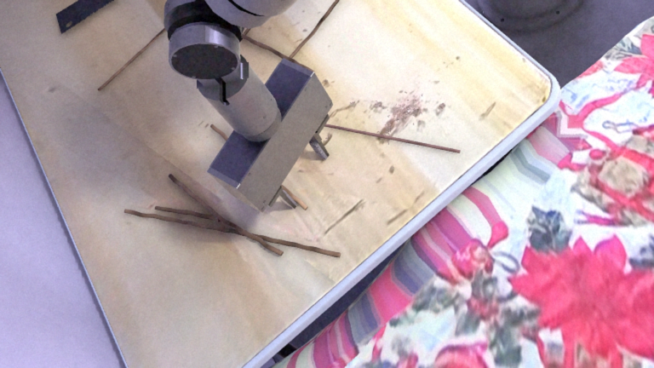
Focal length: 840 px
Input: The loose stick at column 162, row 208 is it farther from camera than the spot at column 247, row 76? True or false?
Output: true
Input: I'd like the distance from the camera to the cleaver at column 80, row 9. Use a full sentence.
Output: Relative to the camera, the cleaver at column 80, row 9 sits at a depth of 135.8 centimetres.
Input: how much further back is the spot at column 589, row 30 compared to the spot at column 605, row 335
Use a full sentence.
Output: Taking the spot at column 605, row 335 as the reference, the spot at column 589, row 30 is farther away by 48.9 centimetres.
